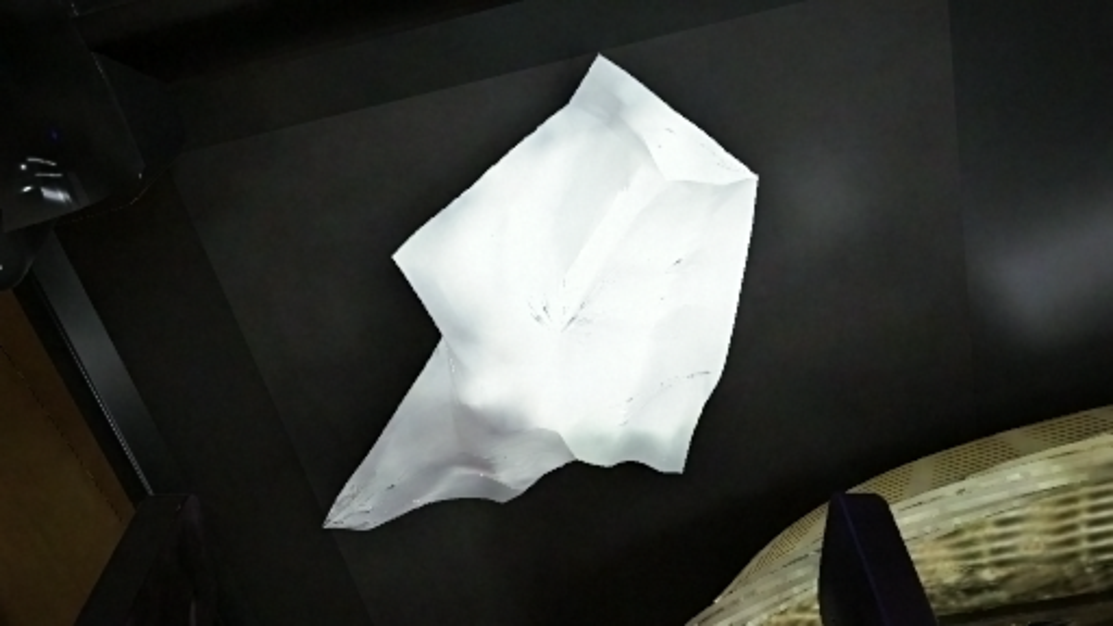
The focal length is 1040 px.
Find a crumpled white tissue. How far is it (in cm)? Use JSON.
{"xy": [596, 322], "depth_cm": 21.3}
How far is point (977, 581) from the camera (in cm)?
25.9
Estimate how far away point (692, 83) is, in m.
0.20
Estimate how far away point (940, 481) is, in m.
0.20
